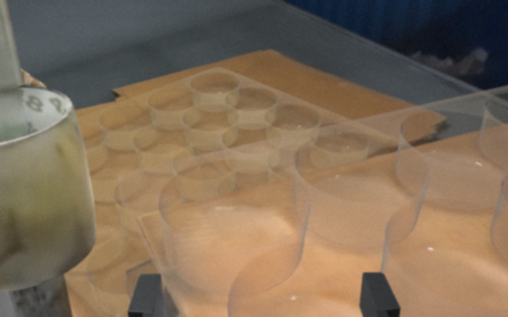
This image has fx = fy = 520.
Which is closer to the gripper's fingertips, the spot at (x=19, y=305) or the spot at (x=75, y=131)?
Looks like the spot at (x=75, y=131).

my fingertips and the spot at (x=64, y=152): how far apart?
About 6.2 inches straight-line.

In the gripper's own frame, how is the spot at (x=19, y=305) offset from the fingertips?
Shift 6.8 inches left, 5.7 inches down and 6.7 inches forward.

